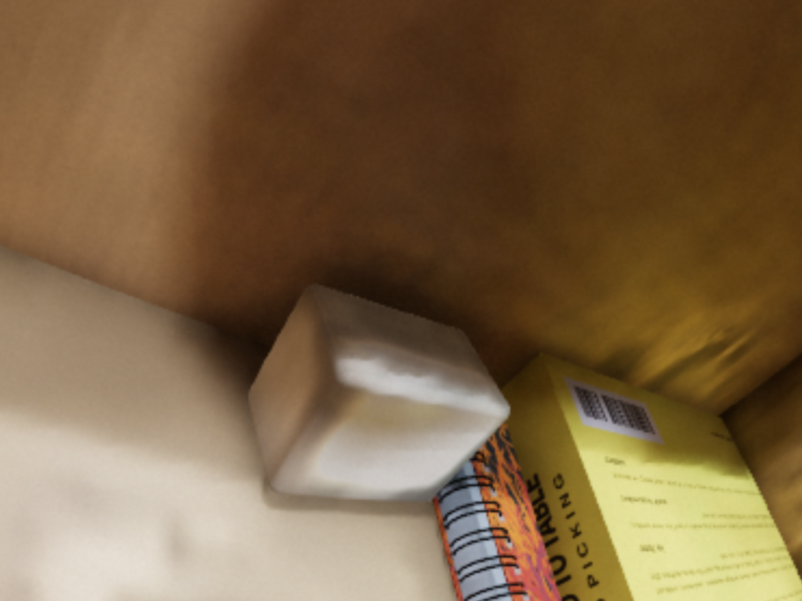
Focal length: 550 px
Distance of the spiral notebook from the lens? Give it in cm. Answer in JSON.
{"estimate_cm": 13.8}
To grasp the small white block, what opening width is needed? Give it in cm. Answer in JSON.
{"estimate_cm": 6.1}
